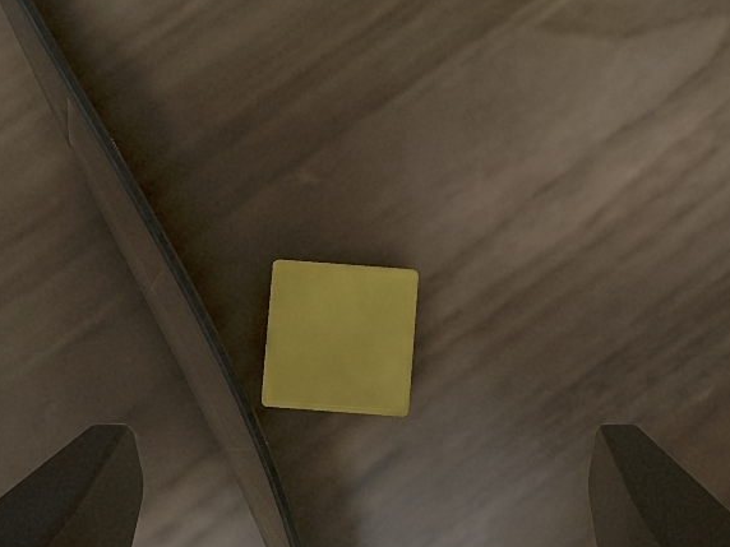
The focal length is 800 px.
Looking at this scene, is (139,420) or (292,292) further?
(139,420)

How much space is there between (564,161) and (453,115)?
2.5 centimetres

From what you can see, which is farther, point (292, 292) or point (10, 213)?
point (10, 213)

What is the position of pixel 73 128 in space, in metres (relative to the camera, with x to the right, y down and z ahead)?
(-0.055, -0.028, 0.154)

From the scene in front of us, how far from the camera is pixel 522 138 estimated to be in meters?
0.16

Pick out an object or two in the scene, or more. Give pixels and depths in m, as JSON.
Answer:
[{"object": "dark belt", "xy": [220, 397], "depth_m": 0.147}]

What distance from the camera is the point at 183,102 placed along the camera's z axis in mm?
167

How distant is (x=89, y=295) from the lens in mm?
166

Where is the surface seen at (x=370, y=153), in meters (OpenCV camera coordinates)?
(0.001, -0.025, 0.165)

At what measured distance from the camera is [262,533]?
159mm

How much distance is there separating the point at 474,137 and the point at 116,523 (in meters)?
0.11

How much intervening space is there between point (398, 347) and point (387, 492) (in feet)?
0.13

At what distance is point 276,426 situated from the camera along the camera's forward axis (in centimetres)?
16.3

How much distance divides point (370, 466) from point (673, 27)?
0.363ft

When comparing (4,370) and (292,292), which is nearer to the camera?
(292,292)

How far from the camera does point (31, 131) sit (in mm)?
168

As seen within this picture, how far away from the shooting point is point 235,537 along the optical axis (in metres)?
0.16

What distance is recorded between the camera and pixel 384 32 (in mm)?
166
